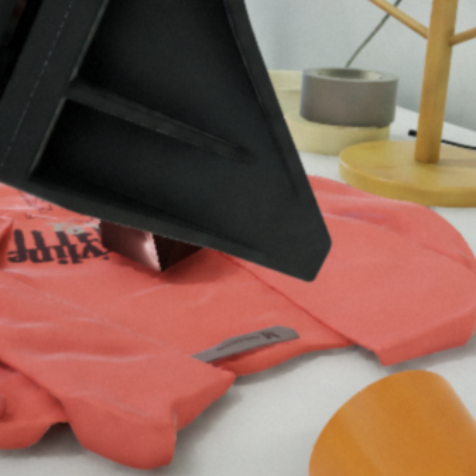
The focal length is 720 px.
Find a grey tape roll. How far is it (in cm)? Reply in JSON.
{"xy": [321, 93], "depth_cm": 74.0}
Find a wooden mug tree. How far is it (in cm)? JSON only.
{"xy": [424, 161], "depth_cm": 65.2}
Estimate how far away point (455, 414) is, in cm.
22.7
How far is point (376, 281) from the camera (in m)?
0.408
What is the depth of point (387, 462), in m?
0.214
